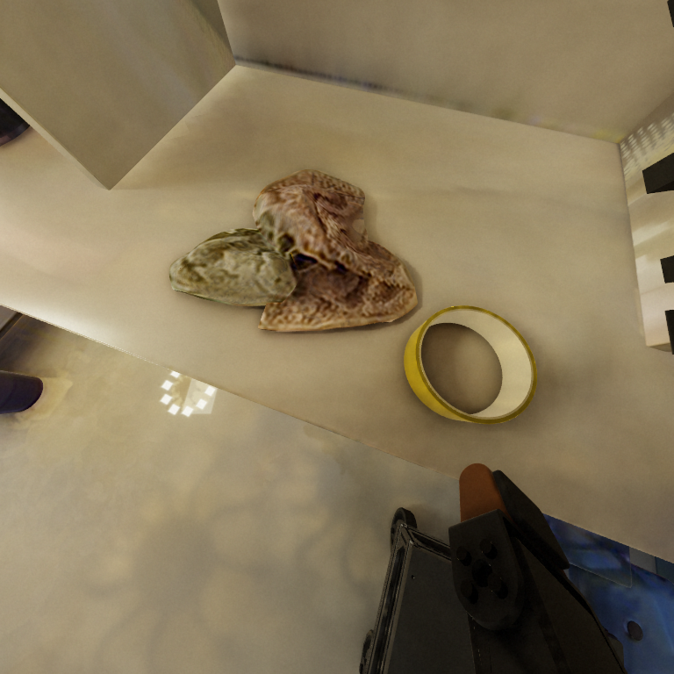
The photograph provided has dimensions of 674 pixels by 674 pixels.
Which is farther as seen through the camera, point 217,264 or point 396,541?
point 396,541

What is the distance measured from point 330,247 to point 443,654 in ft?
3.097

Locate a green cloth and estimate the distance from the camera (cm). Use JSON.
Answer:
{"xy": [231, 261], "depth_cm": 15.1}

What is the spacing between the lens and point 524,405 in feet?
0.414

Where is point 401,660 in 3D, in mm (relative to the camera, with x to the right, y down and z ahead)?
(156, 782, 485)

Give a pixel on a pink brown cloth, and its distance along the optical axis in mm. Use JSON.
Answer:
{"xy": [349, 295], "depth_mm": 162}

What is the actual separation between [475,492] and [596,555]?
4.136ft

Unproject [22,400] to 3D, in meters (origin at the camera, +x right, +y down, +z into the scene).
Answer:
(-1.554, 0.314, 0.991)

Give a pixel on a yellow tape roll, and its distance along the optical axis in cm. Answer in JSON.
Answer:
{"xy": [520, 397], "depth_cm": 13.0}

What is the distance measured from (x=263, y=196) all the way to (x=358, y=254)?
98mm

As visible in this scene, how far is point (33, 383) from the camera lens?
103.3 centimetres

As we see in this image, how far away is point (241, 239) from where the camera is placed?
0.551 ft

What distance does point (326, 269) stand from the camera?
15.9 cm

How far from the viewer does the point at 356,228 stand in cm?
18.3

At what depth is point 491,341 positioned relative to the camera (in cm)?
16.1

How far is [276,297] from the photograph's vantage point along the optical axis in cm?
15.9

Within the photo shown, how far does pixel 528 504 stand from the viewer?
0.257 feet

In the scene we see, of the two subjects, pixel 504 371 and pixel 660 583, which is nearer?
pixel 504 371

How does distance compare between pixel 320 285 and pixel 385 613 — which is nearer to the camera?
pixel 320 285

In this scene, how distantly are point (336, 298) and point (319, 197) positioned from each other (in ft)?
0.297
